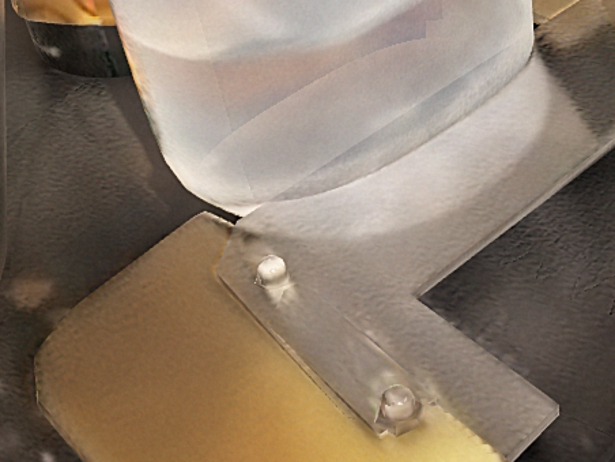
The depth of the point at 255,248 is 0.294 m.
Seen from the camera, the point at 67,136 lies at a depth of 0.352 m.
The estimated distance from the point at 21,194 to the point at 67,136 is 0.022 m.
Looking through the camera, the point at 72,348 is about 0.285 m away.
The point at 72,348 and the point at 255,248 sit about 0.041 m from each other.
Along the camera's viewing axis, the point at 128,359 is 0.280 m out.
